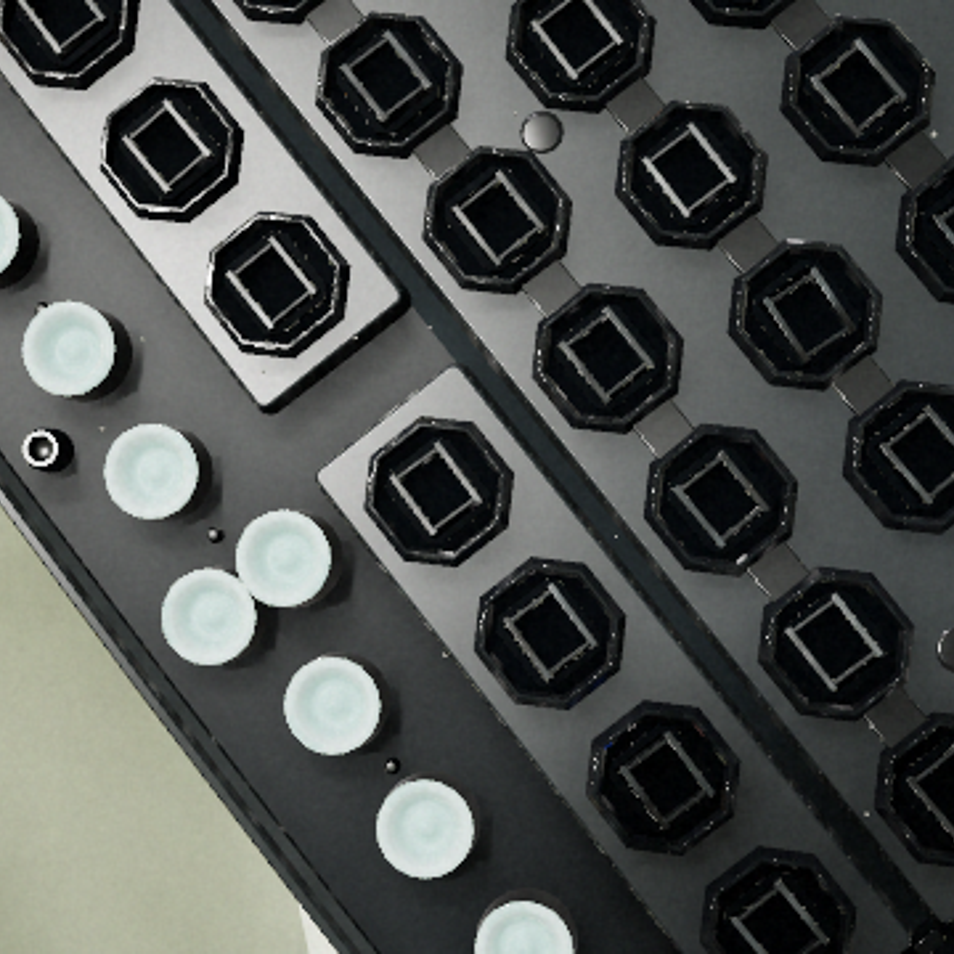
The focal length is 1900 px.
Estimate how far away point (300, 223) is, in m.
0.20
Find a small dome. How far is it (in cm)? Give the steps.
Position in the image: (425, 820)
Endpoints: (425, 779), (425, 877)
Size in pixels = 877 − 779 = 98 px
Real size ≈ 1.0 cm
Distance = focal length × real size / size in pixels = 1900 × 1.0 / 98 = 19.4 cm
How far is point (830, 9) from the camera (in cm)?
19.9
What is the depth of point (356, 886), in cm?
20.0
